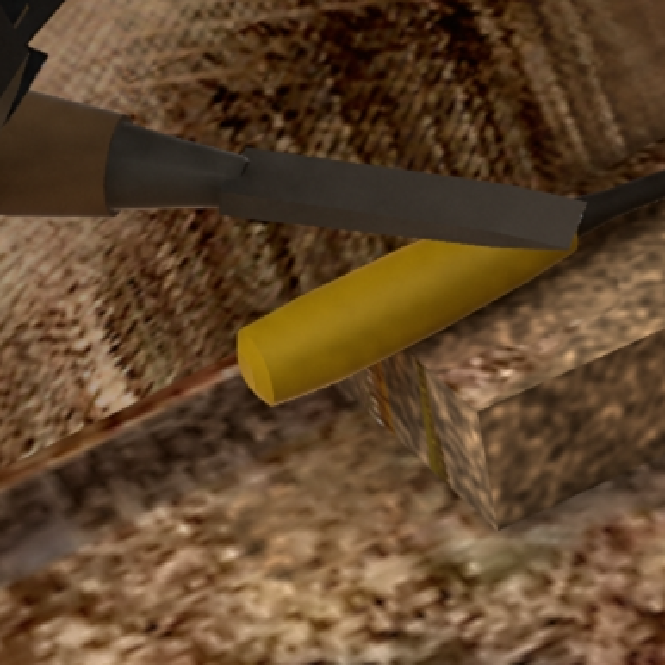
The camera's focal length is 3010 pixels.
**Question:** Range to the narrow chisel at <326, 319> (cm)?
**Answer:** 85.3 centimeters

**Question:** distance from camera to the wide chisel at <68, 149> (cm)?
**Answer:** 68.3 centimeters

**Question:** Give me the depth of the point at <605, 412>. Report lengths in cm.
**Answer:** 86.9 centimeters

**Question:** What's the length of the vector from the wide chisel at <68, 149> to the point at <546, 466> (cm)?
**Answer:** 23.7 centimeters

